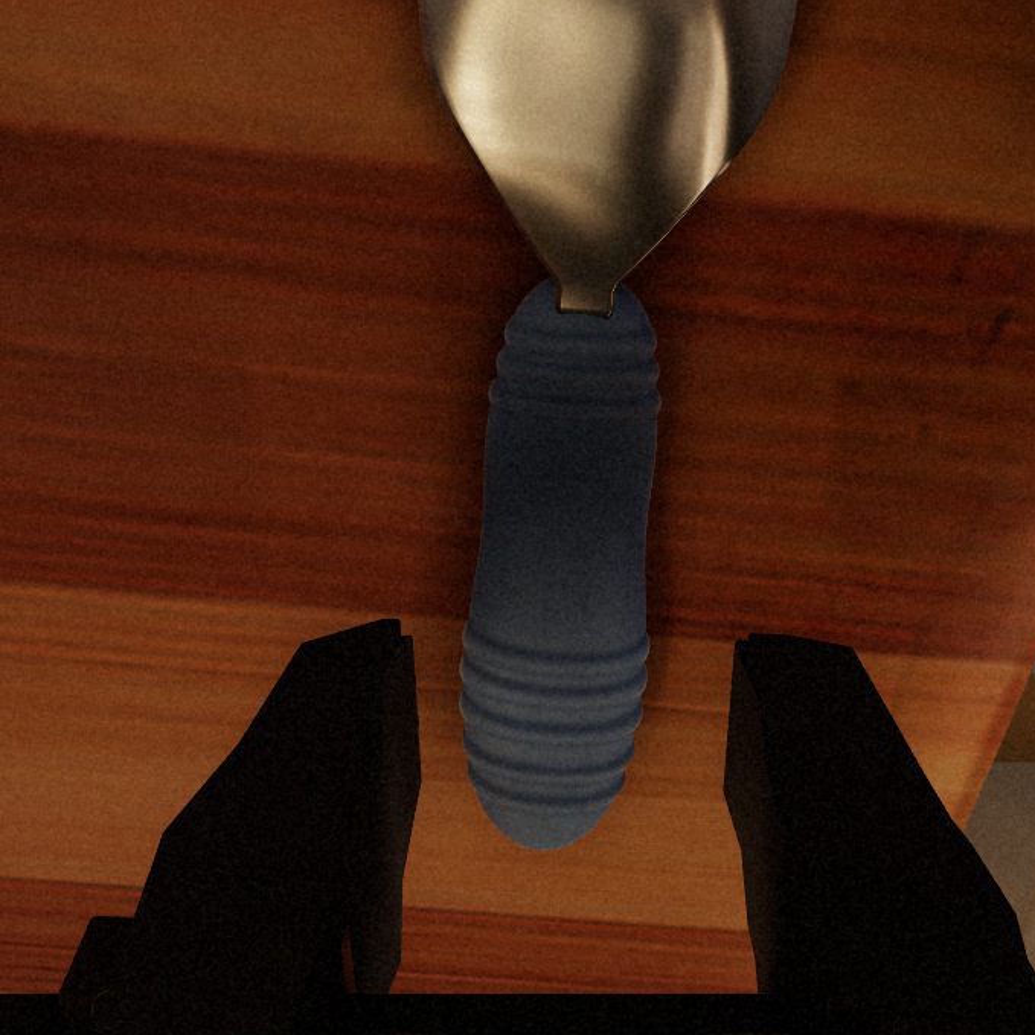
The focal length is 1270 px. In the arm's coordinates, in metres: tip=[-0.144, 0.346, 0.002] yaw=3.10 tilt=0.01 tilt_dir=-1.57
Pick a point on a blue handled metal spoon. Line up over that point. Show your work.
Blue handled metal spoon: at (546, 89)
Where the gripper would land: (585, 596)
Gap right in the picture ~ -0.004 m
Gap up in the picture ~ 0.061 m
Picture right, in the arm's axes = (cos(yaw), sin(yaw)) = (cos(3.10), sin(3.10)) = (-0.999, 0.042)
Picture up, in the arm's axes = (-sin(yaw), cos(yaw)) = (-0.042, -0.999)
Move = gap right * picture right + gap up * picture up = -0.004 * (-0.999, 0.042) + 0.061 * (-0.042, -0.999) = (0.001, -0.061) m
New position = tip + move = (-0.144, 0.346) + (0.001, -0.061) = (-0.143, 0.285) m
Length of the move = sqrt(0.001**2 + (-0.061)**2) = 0.061 m
Already lined up (within 0.02 m)? 0.061 >= 0.02, so no
